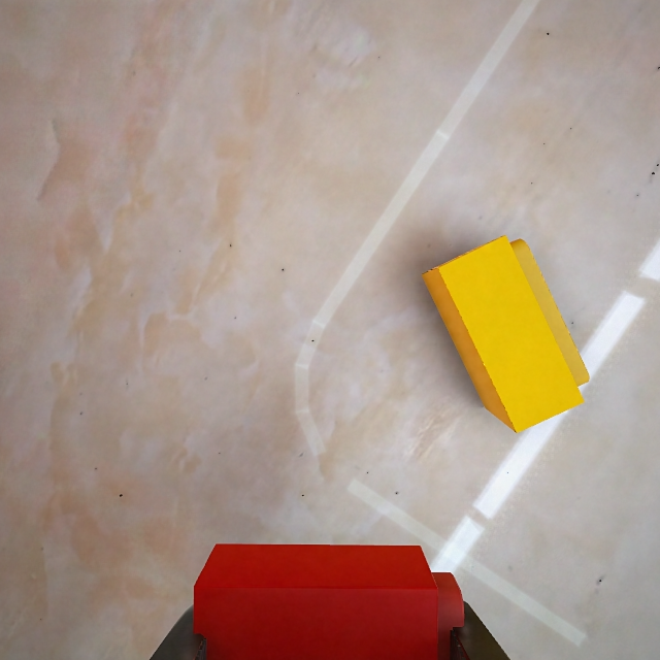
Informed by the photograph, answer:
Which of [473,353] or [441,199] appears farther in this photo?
[441,199]

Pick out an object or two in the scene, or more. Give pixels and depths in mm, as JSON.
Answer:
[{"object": "yellow toy brick", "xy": [543, 377], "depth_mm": 132}]

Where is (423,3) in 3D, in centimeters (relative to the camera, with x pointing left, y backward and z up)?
(-2.9, -15.9, 10.2)

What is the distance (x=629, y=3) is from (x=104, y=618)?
26.1cm

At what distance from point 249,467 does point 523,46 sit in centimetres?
16.0

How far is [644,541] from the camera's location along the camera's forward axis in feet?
0.541

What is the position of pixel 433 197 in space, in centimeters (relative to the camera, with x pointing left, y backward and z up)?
(-3.3, -16.2, 4.2)

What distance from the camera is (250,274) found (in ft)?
0.545

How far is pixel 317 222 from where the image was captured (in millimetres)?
164

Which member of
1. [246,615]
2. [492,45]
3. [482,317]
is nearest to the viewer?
[246,615]

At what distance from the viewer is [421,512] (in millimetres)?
168

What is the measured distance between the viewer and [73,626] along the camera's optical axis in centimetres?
17.5

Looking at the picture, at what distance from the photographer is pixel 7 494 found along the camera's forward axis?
6.83 inches

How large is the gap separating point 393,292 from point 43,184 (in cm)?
12.0

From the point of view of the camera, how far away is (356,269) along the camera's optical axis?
0.164m

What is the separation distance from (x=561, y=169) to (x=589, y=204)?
14 millimetres

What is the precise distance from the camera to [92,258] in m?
0.168

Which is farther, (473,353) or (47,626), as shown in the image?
(47,626)
